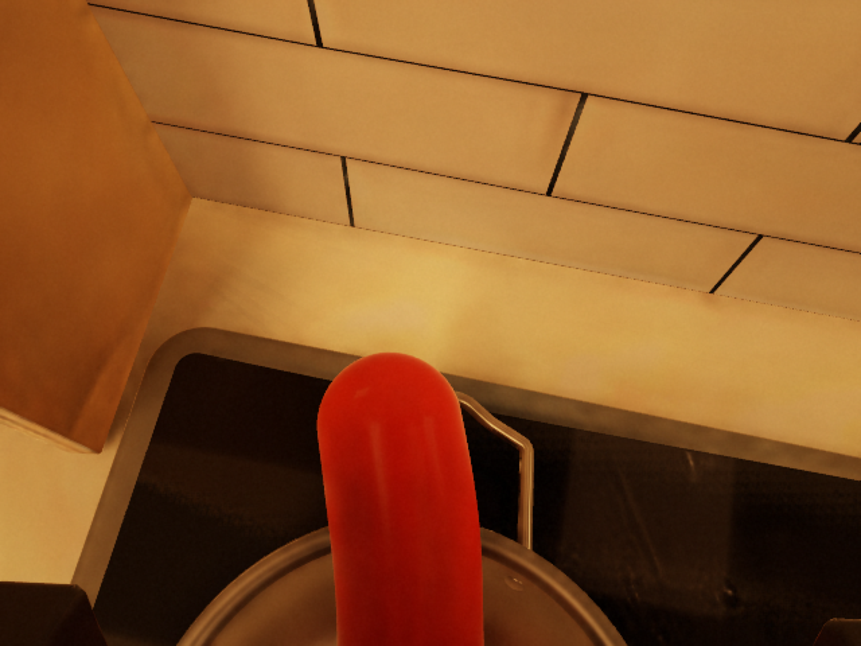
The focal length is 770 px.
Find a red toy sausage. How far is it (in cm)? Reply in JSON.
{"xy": [413, 564], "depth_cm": 12.4}
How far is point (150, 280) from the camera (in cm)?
19.8
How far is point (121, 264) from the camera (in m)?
0.181
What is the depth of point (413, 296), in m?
0.205
